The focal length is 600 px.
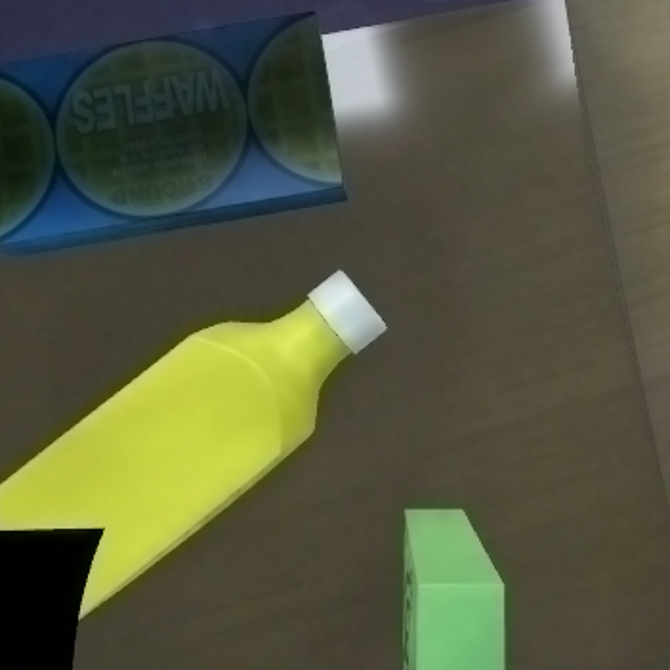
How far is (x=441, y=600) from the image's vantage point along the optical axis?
13.2 cm

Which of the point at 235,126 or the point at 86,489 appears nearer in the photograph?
the point at 86,489

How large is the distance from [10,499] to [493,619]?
150 millimetres

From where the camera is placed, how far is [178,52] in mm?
224

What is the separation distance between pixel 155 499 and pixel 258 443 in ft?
0.117

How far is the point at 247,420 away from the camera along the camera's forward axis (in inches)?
7.53

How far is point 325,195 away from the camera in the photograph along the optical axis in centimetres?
22.2

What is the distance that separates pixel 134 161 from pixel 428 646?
18.5cm

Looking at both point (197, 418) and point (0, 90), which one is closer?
point (197, 418)

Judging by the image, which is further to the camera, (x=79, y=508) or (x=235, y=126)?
(x=235, y=126)

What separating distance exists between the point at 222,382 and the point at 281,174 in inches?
3.10

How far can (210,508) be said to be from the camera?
192 millimetres

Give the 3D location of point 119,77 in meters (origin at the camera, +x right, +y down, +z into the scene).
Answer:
(-0.079, -0.096, 0.226)

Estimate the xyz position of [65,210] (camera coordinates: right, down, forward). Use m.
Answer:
(-0.097, -0.046, 0.226)

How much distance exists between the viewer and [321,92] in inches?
8.55

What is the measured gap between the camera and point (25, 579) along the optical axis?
0.63 inches

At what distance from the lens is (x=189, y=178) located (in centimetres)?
22.1

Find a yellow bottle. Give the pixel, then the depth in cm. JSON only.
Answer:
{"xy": [239, 376], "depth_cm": 19.2}
